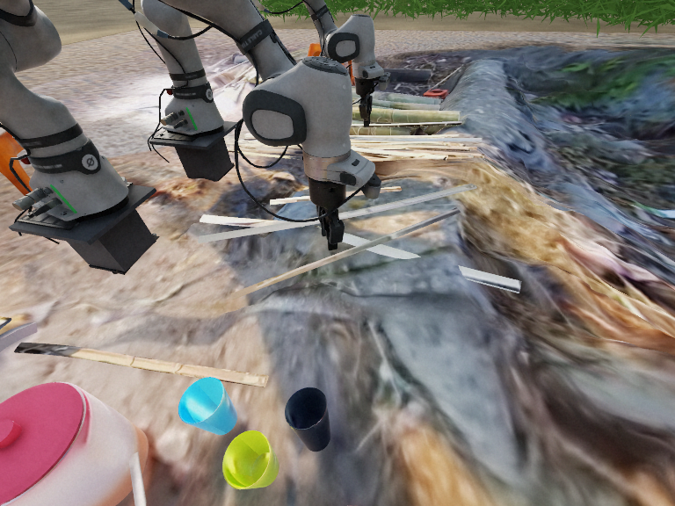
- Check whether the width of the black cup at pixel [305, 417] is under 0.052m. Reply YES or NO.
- NO
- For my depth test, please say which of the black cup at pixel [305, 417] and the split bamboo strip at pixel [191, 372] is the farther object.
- The split bamboo strip
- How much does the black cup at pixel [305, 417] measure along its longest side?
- 0.103m
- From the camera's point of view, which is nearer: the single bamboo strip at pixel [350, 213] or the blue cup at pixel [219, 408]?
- The blue cup
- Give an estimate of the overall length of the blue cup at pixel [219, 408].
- 0.105m
